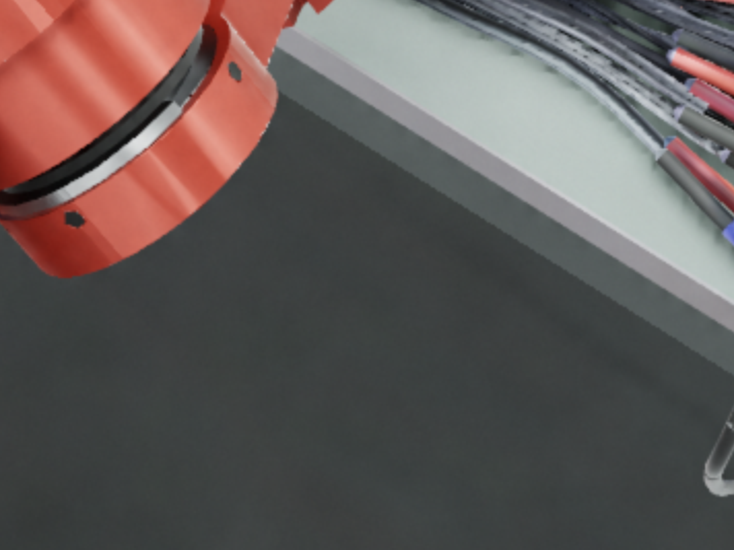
[request] Seen from the camera, which is farther off, the spot at pixel x=693, y=536 or the spot at pixel x=631, y=215?
[reply] The spot at pixel x=693, y=536.
[request] If you measured from the camera, would the spot at pixel x=95, y=513 or the spot at pixel x=609, y=38 be closer?
[reply] The spot at pixel x=609, y=38.
[request] Give me the range from the camera to the spot at pixel x=644, y=511. Measure in meters.
[reply] About 1.83 meters.
[request] What's the z-distance of the spot at pixel x=234, y=448 from the camera? Measure in meters.
[reply] About 1.82 meters.
[request] Find the depth of the spot at pixel x=324, y=316. Measure in meters.
[reply] About 1.85 meters.
[request] Find the distance between the spot at pixel x=234, y=448 and the spot at pixel x=693, y=536. Measure in meters.
[reply] About 0.29 meters.
